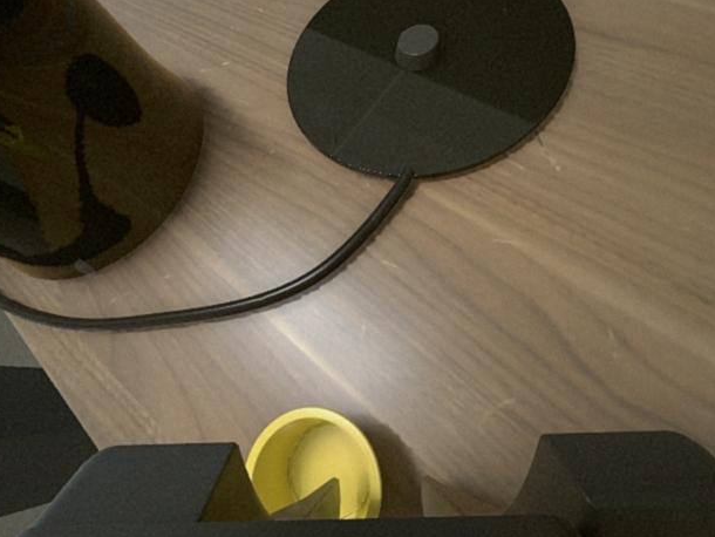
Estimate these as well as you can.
How far is the kettle power cable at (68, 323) from the end effector fingertips? Use millimeters.
about 199 mm
Where is the spot at (75, 205) left-right relative to the gripper fingers, and how far? Use millimeters.
left 159 mm
In this picture, the spot at (15, 321) is left of the gripper or right?
left
